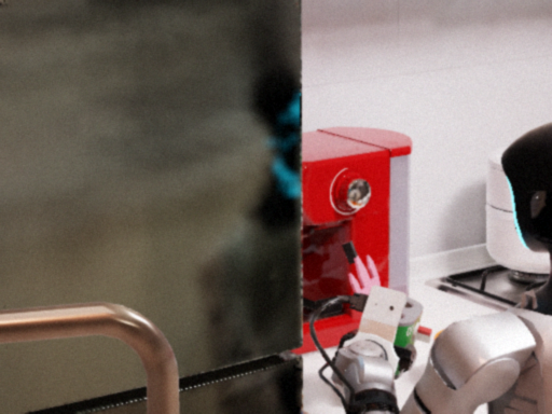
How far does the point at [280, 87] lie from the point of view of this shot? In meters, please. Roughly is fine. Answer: 2.0
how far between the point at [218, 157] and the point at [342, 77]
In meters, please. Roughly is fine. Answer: 0.9
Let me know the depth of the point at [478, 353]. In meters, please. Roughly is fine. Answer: 1.9
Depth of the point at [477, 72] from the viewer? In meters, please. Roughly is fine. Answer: 3.0
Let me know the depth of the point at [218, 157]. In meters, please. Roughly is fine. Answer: 2.0
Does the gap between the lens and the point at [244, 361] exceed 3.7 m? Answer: No.
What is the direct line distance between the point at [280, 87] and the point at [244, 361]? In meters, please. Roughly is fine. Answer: 0.3
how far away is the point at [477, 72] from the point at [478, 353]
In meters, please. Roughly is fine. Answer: 1.1
